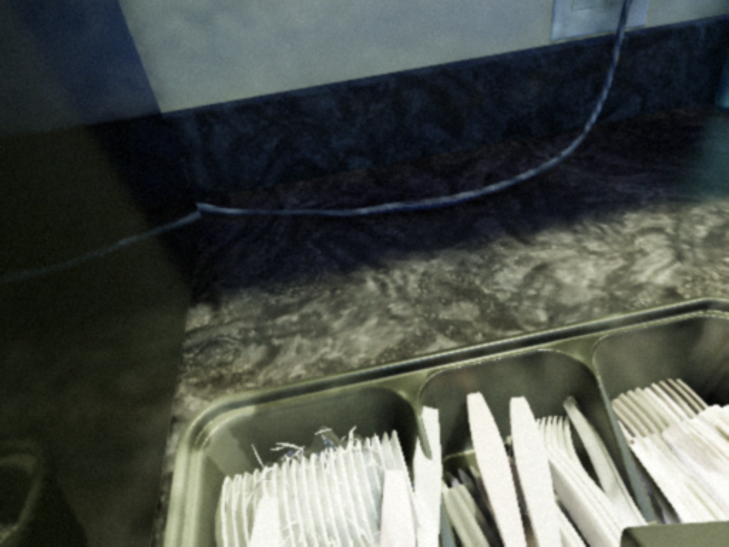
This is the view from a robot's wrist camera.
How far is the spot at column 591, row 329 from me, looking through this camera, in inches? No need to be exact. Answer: 10 in.
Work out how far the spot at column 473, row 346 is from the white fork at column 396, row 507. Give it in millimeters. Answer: 90 mm.
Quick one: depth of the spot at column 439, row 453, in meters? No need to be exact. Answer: 0.23 m.
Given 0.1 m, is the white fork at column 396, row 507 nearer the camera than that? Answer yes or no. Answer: No.
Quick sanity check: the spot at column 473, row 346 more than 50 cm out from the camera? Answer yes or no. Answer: No.
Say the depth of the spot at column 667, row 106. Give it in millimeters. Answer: 603 mm.
